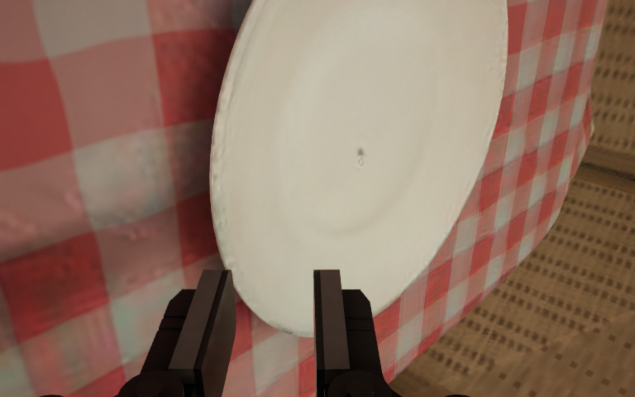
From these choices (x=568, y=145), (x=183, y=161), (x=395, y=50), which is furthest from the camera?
(x=568, y=145)

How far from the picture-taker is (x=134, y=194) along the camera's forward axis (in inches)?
7.54

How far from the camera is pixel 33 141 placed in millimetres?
161

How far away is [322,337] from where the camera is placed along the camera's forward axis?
118 millimetres

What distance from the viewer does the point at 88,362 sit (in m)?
0.200

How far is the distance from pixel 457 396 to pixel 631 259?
0.723 meters

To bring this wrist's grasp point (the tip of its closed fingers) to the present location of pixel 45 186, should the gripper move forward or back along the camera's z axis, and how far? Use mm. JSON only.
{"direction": "forward", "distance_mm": 26}

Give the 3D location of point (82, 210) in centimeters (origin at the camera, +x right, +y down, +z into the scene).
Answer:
(-7.6, 0.4, 17.9)

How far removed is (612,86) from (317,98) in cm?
71.5

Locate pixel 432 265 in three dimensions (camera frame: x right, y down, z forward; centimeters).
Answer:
(8.0, 4.6, 38.3)

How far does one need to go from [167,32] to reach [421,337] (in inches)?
11.95

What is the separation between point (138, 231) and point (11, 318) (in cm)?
4.8

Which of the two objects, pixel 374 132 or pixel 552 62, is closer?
pixel 374 132

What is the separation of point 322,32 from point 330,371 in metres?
0.149

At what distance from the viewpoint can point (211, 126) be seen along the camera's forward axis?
206mm

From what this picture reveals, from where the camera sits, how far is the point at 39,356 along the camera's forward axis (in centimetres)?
18.5

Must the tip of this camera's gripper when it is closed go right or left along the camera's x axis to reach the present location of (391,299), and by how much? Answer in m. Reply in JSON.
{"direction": "right", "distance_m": 0.053}

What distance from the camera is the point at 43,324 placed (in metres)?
0.182

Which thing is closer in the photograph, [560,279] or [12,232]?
[12,232]

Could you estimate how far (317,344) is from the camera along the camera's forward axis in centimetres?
11.6

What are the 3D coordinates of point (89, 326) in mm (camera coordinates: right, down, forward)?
(-81, 45, 196)

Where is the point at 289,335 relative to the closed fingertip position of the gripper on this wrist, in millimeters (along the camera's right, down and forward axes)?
(-3, 41, 145)

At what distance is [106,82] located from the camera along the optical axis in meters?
0.171

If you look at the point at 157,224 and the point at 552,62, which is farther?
the point at 552,62

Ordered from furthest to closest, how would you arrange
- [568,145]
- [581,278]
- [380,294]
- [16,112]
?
1. [581,278]
2. [568,145]
3. [380,294]
4. [16,112]

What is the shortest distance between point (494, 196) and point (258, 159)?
0.264m

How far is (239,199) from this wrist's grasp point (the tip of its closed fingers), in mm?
71
